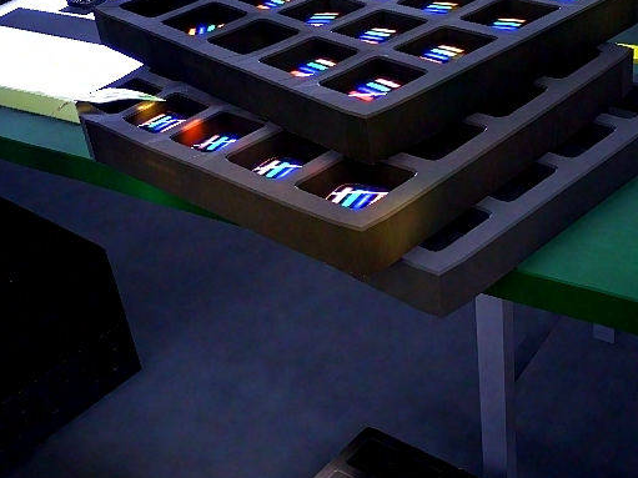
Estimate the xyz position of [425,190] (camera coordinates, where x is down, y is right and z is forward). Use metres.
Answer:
(-0.033, 0.071, 0.623)

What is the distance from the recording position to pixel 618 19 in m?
0.782

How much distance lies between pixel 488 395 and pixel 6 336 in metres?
0.806

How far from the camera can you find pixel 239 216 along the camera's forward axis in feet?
2.230

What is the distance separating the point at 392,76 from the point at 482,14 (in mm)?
126

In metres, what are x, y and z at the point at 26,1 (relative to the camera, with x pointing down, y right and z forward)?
(-0.326, -0.401, 1.276)

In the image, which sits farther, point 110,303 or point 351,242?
point 110,303

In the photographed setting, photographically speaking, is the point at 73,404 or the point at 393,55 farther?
the point at 73,404

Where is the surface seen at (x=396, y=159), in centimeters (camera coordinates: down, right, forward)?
(-5.7, 5.5, 66.3)

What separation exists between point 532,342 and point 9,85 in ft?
2.711

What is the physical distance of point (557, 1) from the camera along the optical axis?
772 mm

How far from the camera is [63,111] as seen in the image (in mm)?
982

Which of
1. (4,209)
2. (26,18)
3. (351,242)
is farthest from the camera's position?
(4,209)

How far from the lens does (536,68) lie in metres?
0.732

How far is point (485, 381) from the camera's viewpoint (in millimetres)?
1301

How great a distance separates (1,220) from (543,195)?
1414 mm

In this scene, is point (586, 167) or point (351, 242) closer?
point (351, 242)

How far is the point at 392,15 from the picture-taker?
0.810m

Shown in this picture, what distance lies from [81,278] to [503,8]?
3.461 ft

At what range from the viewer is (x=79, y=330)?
66.14 inches

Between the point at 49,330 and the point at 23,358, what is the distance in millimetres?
65

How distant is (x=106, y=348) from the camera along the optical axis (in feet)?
5.714

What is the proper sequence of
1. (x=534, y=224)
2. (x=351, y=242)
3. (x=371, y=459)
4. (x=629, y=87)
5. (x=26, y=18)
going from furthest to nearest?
(x=371, y=459) → (x=26, y=18) → (x=629, y=87) → (x=534, y=224) → (x=351, y=242)
